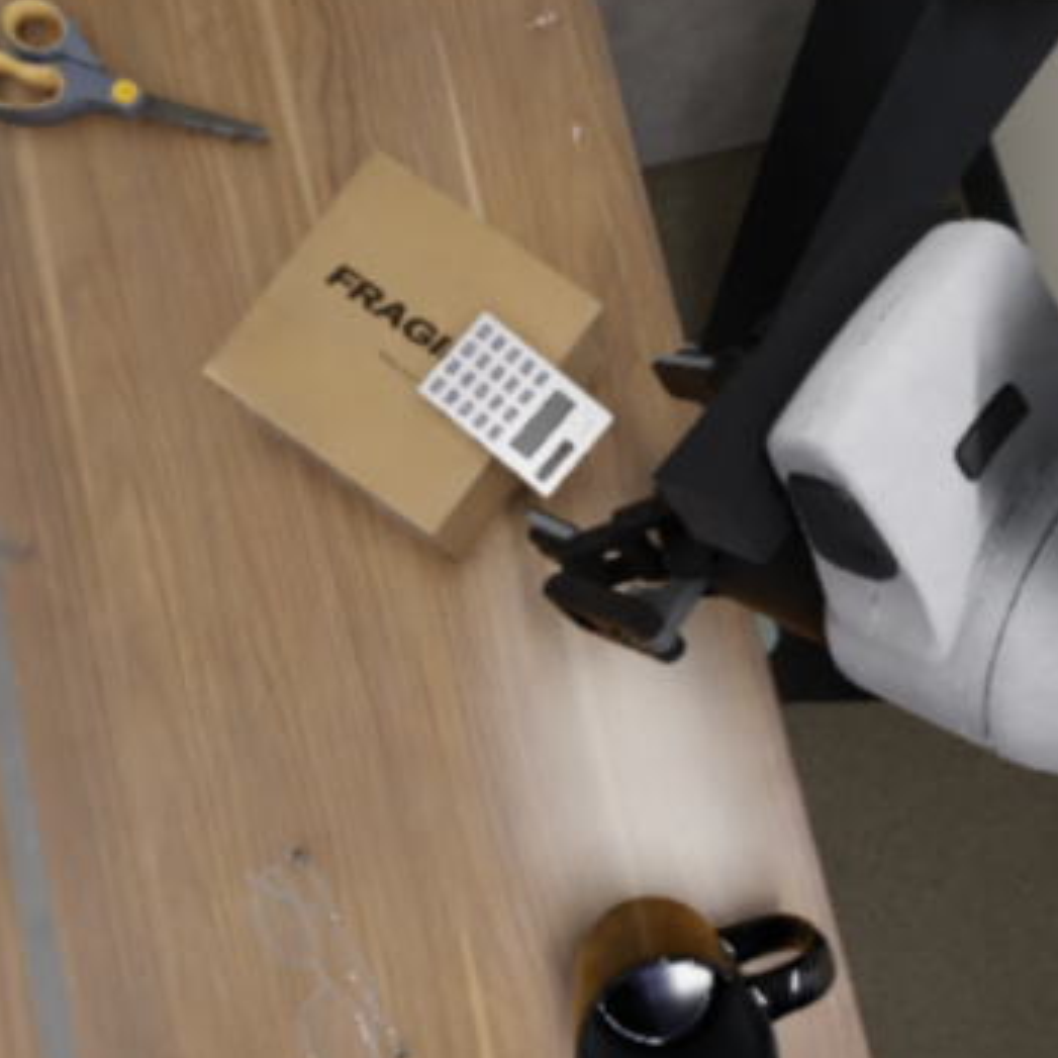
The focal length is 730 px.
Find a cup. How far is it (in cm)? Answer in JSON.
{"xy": [635, 1041], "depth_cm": 42.0}
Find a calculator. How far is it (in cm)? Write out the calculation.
Pixel: (556, 422)
Opposite edges: (448, 349), (582, 459)
Apparent size = sqrt((582 - 448)^2 + (459 - 349)^2) = 173 px
Actual size: about 8.8 cm
Distance = focal length * actual size / apparent size = 730 * 8.8 / 173 = 37.1 cm
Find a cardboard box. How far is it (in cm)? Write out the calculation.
Pixel: (389, 231)
Opposite edges: (327, 474), (499, 232)
Apparent size = sqrt((499 - 327)^2 + (474 - 232)^2) = 297 px
Actual size: about 15.6 cm
Distance = focal length * actual size / apparent size = 730 * 15.6 / 297 = 38.3 cm
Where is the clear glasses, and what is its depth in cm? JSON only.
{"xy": [338, 1026], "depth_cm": 40.1}
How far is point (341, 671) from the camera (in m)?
0.449
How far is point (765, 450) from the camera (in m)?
0.163
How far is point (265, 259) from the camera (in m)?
0.475
